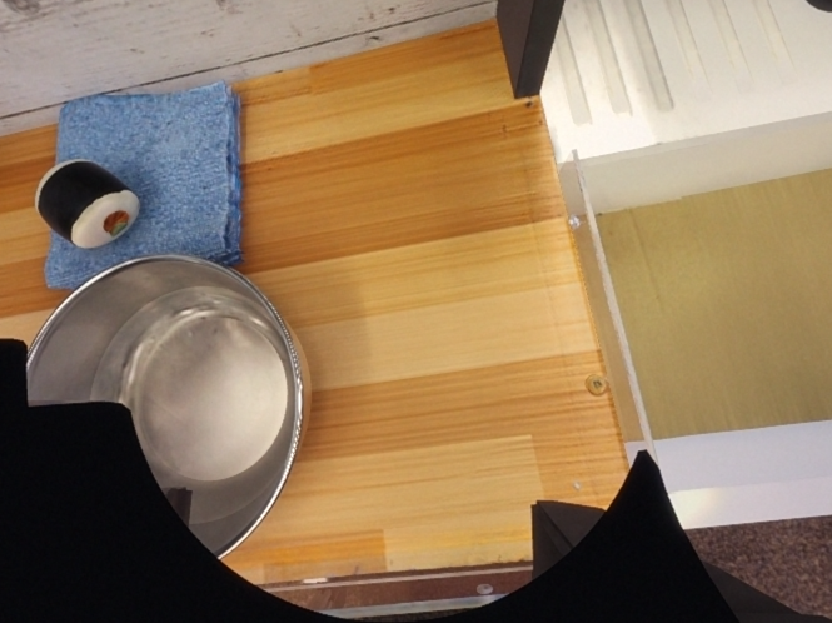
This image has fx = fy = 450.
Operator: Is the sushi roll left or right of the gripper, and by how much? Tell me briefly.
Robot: It comes to 4.9 in to the left.
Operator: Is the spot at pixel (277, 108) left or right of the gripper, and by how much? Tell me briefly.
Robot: It comes to 2.1 in to the left.
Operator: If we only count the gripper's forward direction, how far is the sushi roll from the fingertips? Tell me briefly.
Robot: 4.3 in in the pointing direction.
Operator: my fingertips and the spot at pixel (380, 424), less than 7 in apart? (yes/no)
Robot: yes
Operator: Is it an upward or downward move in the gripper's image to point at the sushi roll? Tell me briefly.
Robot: Go up.
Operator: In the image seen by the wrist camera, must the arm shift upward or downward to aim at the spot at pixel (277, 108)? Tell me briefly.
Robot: Up, as the camera sees it.
